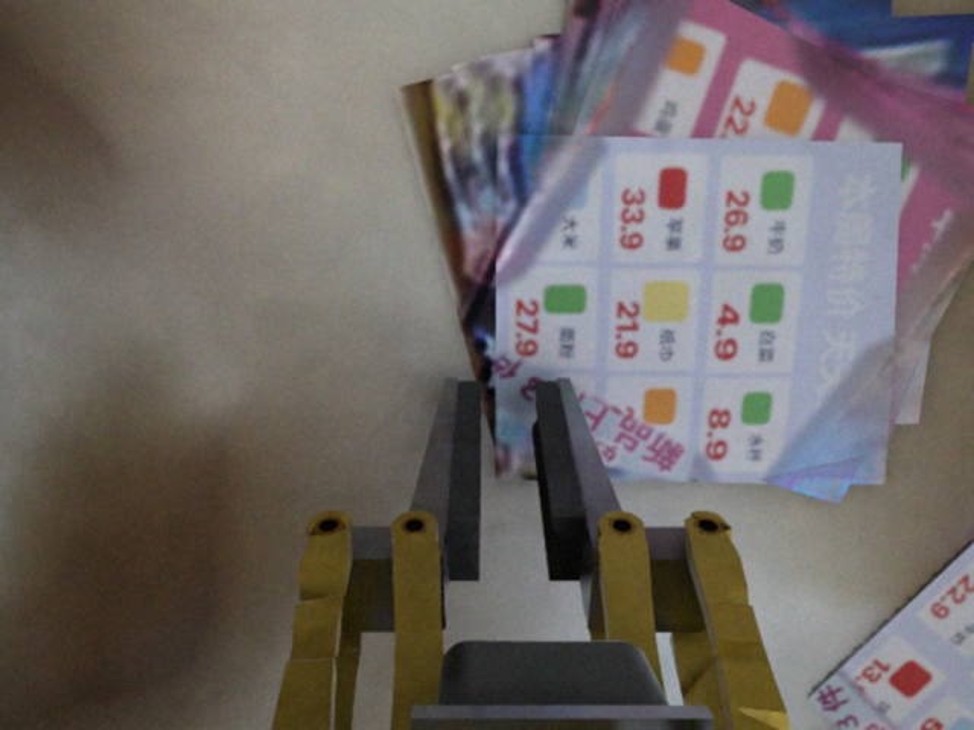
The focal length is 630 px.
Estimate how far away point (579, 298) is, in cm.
21.5
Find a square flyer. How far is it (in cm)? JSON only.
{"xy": [770, 311], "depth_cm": 21.5}
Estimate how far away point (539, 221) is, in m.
0.21
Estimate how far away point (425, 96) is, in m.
0.20
